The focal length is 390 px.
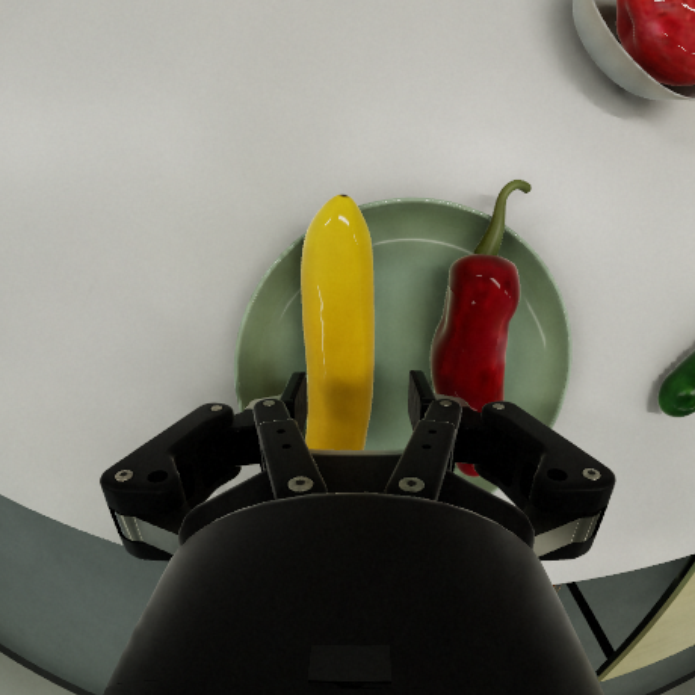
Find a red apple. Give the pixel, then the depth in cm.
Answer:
[677, 40], 11.5 cm

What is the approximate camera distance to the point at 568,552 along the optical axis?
86 mm

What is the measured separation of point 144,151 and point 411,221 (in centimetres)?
17.2

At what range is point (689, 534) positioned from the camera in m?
0.29

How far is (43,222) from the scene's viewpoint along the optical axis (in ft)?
0.70

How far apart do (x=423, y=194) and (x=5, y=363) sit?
0.35 meters

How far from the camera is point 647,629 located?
44.7 cm

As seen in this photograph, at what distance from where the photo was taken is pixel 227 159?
0.20m

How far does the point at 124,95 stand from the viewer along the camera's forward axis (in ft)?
0.63

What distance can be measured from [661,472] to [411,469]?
331mm

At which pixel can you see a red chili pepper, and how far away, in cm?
(494, 287), 17.1 cm

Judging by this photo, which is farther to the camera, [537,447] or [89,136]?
[89,136]

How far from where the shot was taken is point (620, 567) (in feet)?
0.97

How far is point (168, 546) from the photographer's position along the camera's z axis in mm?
85

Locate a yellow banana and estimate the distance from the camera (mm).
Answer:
[342, 334], 187 mm

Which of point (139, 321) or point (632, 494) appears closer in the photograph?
point (139, 321)

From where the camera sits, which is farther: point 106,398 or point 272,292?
point 106,398

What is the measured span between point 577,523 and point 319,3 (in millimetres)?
286

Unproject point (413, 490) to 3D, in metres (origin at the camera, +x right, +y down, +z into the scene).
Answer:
(0.014, 0.032, 0.082)

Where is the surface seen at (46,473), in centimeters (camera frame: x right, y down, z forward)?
(-27.4, 11.6, 27.1)
